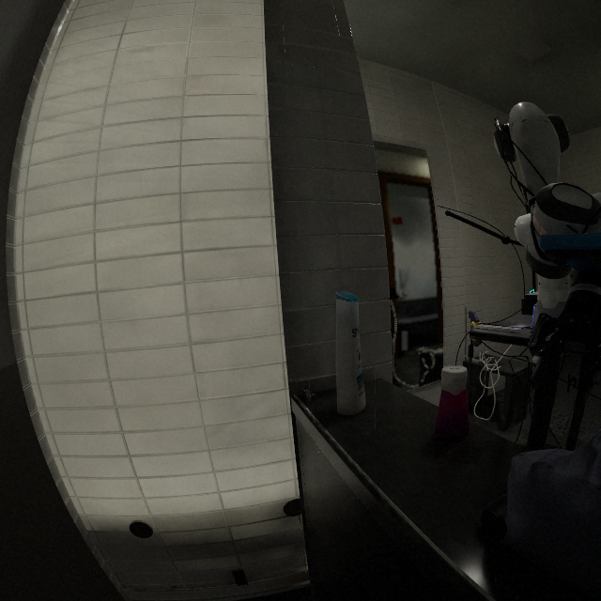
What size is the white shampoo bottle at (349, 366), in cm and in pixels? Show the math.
True span ~ 21.4 cm
Opposite edges: (347, 292), (351, 414)
Apparent span = sqrt((351 - 347)**2 + (414 - 292)**2) = 122 px
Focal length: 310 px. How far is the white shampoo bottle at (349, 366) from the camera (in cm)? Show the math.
Depth = focal length * true span / apparent span = 310 * 21.4 / 122 = 54.4 cm
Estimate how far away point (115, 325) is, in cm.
65.2
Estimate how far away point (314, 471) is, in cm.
53.1
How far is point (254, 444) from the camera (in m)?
0.763
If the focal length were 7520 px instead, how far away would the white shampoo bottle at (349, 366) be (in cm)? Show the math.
Depth = focal length * true span / apparent span = 7520 * 21.4 / 122 = 1319.1 cm
